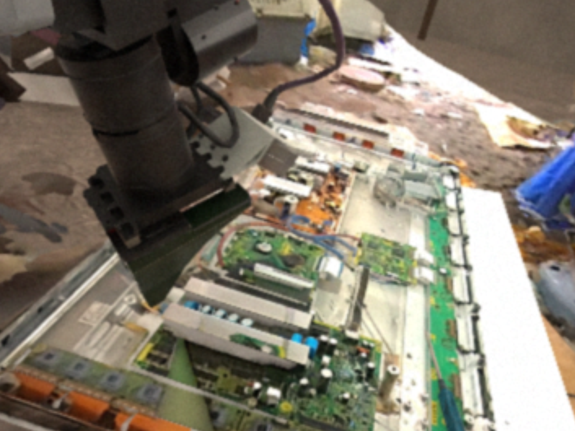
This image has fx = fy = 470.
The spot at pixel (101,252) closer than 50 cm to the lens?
No
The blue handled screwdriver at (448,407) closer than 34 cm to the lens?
No
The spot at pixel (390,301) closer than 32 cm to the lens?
No
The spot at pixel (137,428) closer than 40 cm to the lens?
No
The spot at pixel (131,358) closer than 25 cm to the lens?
No
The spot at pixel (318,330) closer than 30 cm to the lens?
No
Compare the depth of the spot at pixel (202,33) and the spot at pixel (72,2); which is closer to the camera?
The spot at pixel (72,2)
